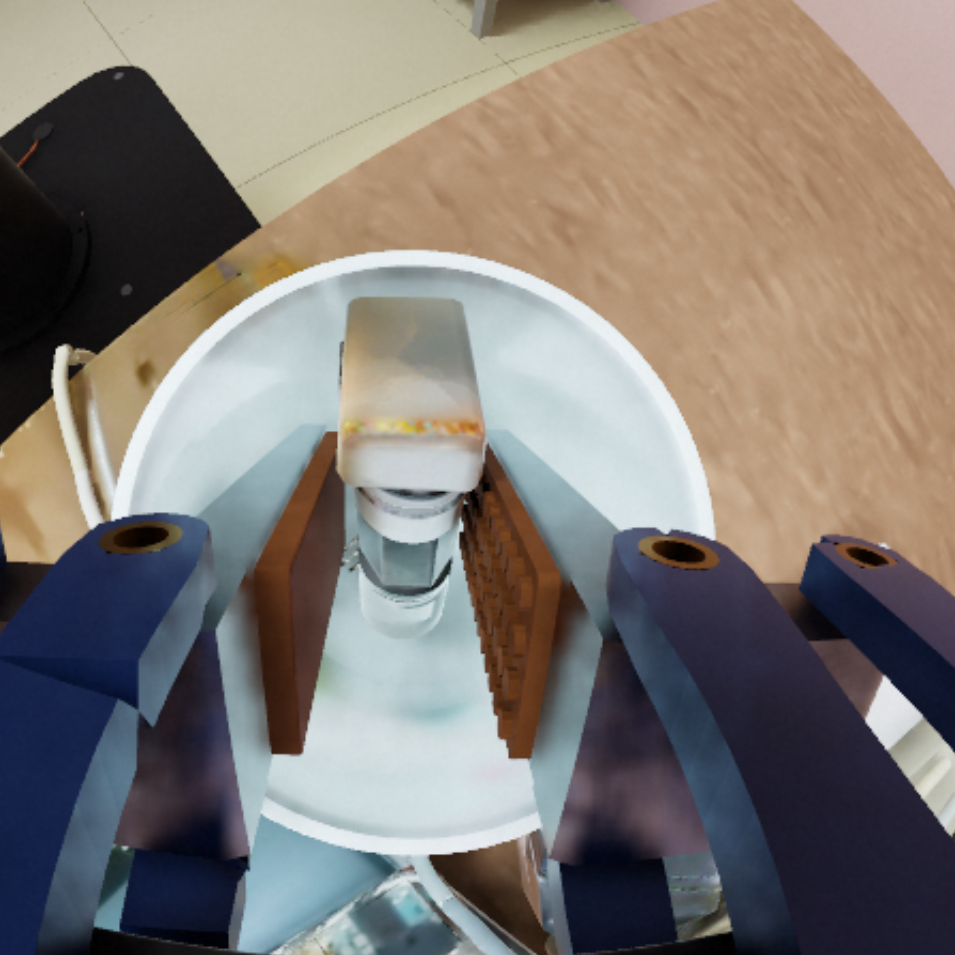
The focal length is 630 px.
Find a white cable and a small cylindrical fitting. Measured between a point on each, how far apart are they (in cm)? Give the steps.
White cable: pixel (84, 490), depth ~ 16.2 cm
Small cylindrical fitting: pixel (394, 424), depth ~ 6.7 cm
Offset in the image plane ~ 8.9 cm
Depth offset = 16.2 - 6.7 = 9.5 cm
Straight-line distance = sqrt(offset in the image plane**2 + depth offset**2) = sqrt(8.9**2 + 9.5**2) = 13.0 cm
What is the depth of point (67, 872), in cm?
1.6
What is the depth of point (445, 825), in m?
0.083
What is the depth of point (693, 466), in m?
0.082
